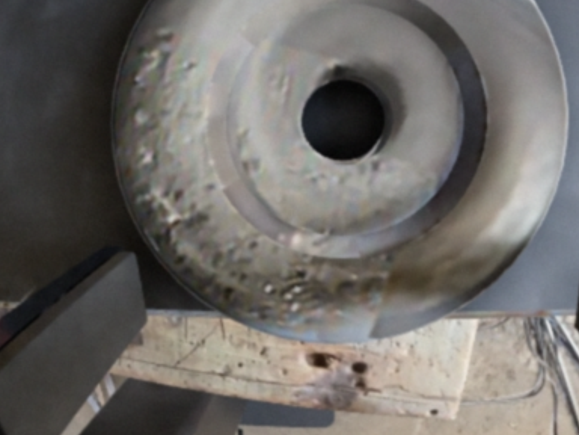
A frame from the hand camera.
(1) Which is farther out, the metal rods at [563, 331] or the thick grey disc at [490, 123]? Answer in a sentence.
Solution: Ranking the metal rods at [563, 331] and the thick grey disc at [490, 123] by depth, the farther comes out as the metal rods.
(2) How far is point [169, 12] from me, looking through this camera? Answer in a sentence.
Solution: The camera sees point [169, 12] at a depth of 72 mm.
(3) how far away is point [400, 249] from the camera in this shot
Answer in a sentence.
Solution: The estimated depth of point [400, 249] from the camera is 78 mm.
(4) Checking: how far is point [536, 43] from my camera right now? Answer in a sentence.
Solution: The distance between the lens and point [536, 43] is 70 mm.
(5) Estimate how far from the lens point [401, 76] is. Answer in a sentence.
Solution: Point [401, 76] lies at roughly 76 mm from the camera.
